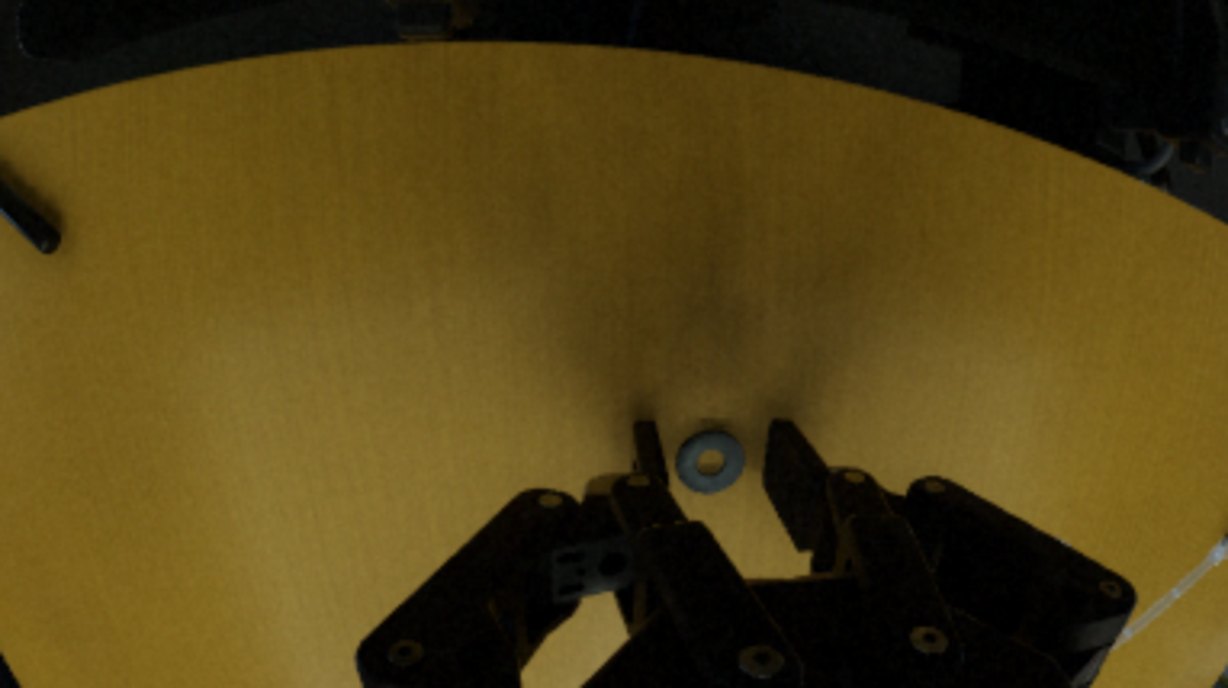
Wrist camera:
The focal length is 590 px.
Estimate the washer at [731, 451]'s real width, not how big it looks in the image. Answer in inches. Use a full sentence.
To fit around the washer at [731, 451], the fingers should spread 0.8 in.
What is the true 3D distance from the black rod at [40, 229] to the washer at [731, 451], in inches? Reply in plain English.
Straight-line distance, the black rod at [40, 229] to the washer at [731, 451]: 9.5 in.
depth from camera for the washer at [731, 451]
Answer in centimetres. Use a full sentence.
The washer at [731, 451] sits 16.6 cm from the camera.
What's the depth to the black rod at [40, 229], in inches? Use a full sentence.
From the viewpoint of this photo, the black rod at [40, 229] is 5.3 in away.
